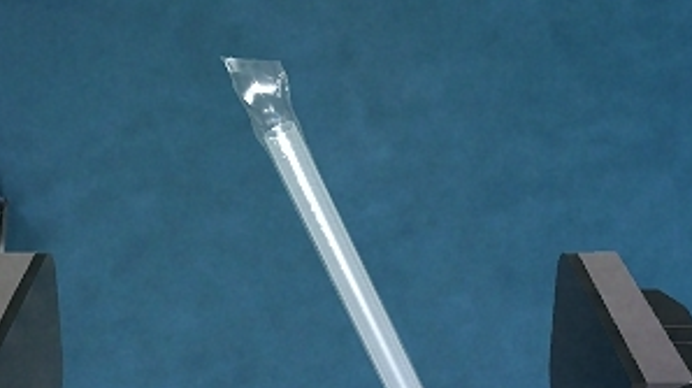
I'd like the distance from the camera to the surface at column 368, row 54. 0.437 meters
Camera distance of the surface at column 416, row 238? 0.462 meters
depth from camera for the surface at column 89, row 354 0.474 meters
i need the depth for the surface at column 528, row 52 0.439 meters
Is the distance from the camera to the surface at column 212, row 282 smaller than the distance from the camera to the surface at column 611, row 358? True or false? False
